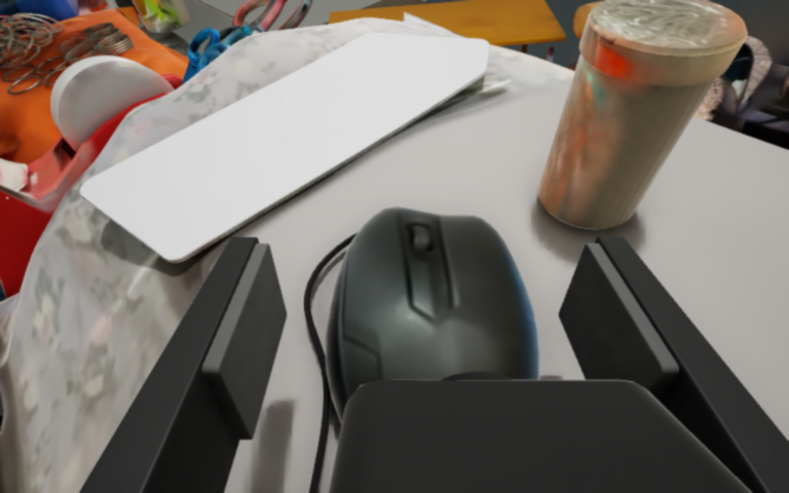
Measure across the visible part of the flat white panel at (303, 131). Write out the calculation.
Real span: about 23.6 cm
Edges: (122, 227), (478, 39)
Span in pixels = sqrt((478 - 122)^2 + (227 - 39)^2) = 403 px
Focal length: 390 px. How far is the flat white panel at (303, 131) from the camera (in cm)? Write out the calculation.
Depth = focal length * real span / span in pixels = 390 * 23.6 / 403 = 22.8 cm
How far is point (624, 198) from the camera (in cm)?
15.1
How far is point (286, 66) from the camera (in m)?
0.261
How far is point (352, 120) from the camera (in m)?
0.225
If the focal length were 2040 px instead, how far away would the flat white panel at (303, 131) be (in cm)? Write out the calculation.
Depth = focal length * real span / span in pixels = 2040 * 23.6 / 403 = 119.5 cm
